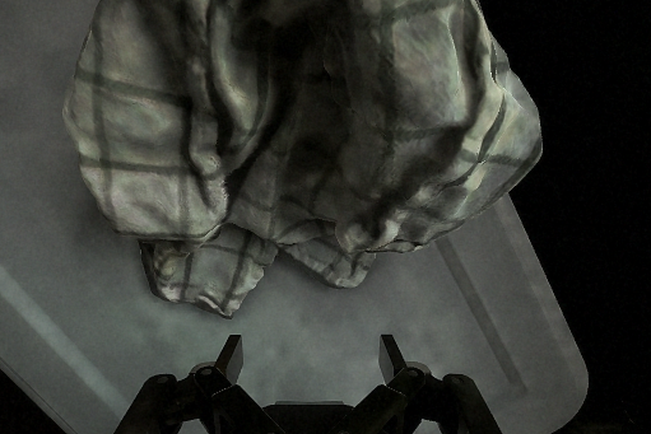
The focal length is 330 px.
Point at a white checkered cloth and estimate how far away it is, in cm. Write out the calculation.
Pixel: (241, 97)
Opposite edges: (70, 137), (541, 137)
Size in pixels = 541 - 70 = 471 px
Physical size: about 21.0 cm
Depth = focal length * physical size / size in pixels = 330 * 21.0 / 471 = 14.7 cm
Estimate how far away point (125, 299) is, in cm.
26.5
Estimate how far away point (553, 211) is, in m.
0.371
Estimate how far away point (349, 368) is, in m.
0.290
